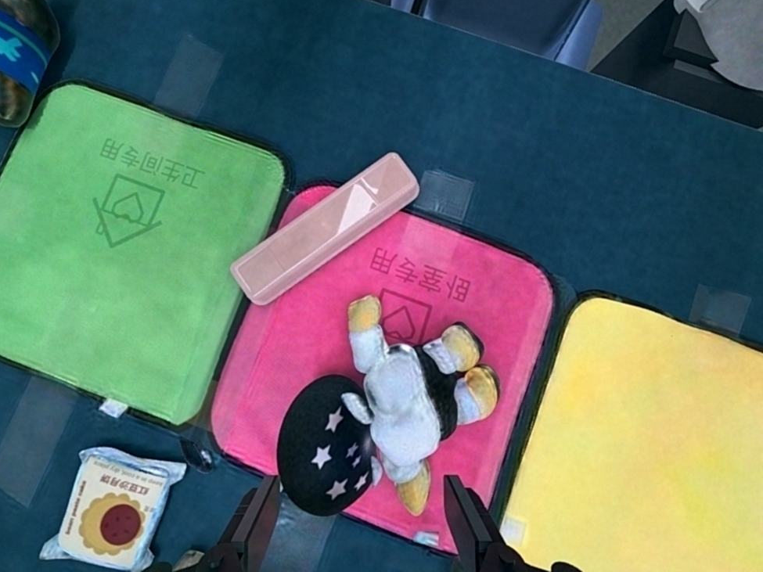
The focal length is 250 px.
gripper aim correction toward the white snack packet located at (117, 508): Left 22.1 cm / down 9.3 cm
TCP delta to the pink case located at (307, 245): Left 5.0 cm / up 14.5 cm / forward 8.6 cm
move to the spot at pixel (375, 69) in tool frame: Right 1.4 cm / up 34.3 cm / forward 11.5 cm
up/down move to align with the green mat located at (142, 329) (tool frame): Up 6.4 cm
